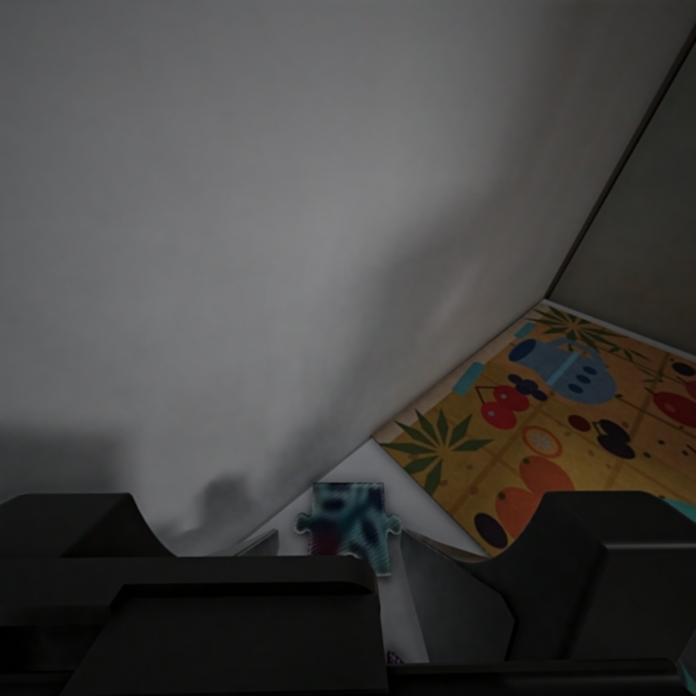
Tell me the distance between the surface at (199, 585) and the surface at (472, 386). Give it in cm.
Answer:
~25.0 centimeters
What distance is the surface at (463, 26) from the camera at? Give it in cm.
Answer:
~8.3 centimeters
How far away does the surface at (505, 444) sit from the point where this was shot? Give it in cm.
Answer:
~20.2 centimeters
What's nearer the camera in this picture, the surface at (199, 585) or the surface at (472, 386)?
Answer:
the surface at (199, 585)
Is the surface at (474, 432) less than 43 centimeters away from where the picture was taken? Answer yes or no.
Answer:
yes
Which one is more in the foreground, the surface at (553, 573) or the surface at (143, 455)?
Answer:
the surface at (553, 573)
